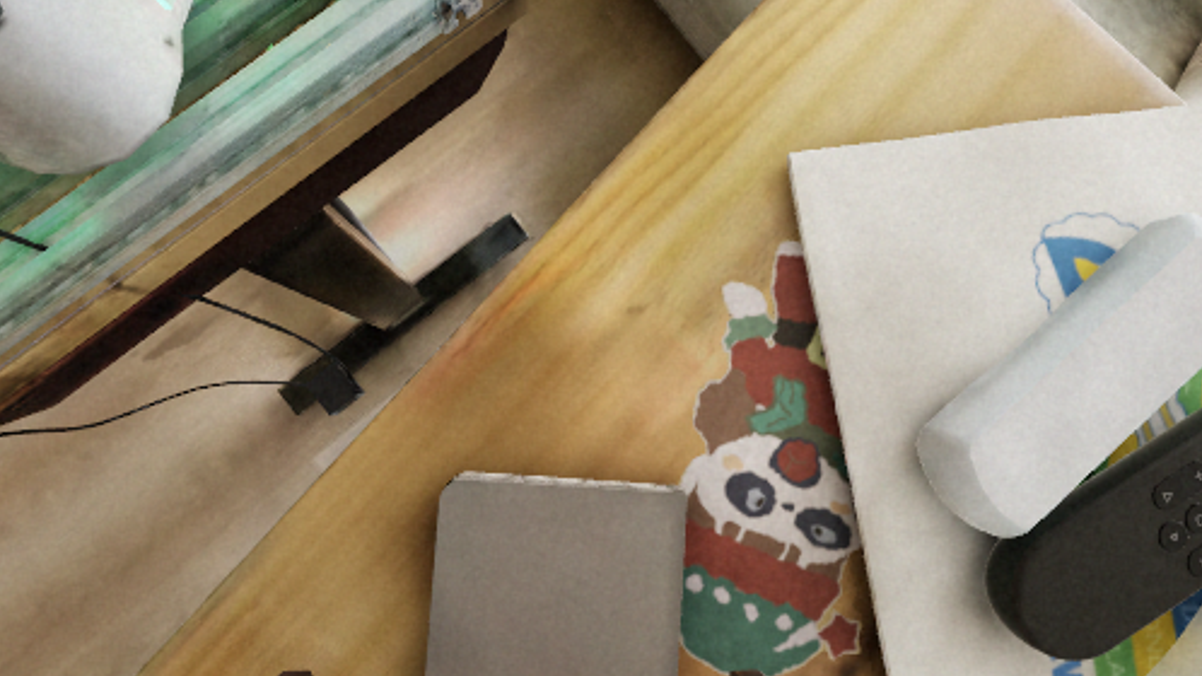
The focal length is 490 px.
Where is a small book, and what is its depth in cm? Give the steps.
Location: (510, 650)
Endpoints: (429, 603), (680, 617)
Span in pixels = √((680 − 429)² + (617 − 603)²) = 251 px
Real span ≈ 7.0 cm
Distance from the camera = focal length × real span ÷ span in pixels = 490 × 7.0 ÷ 251 = 13.7 cm
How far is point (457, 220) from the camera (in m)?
1.122
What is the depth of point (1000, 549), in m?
0.141
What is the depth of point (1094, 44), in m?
0.165
